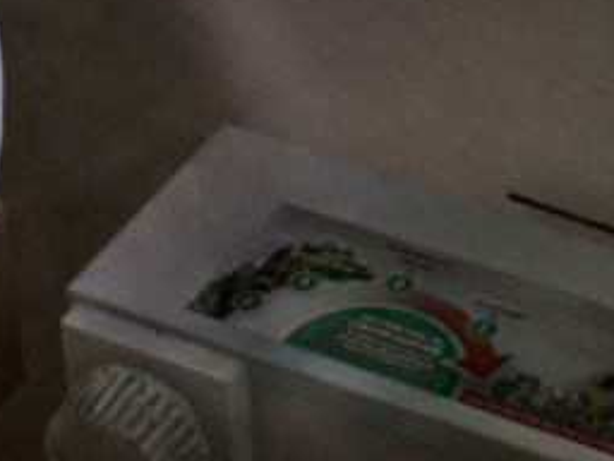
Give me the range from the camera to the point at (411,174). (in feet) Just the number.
4.2
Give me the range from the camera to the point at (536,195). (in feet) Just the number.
4.1
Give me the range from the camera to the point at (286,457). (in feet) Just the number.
4.0
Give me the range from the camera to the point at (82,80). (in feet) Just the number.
4.4
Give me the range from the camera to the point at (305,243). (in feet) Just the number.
4.1
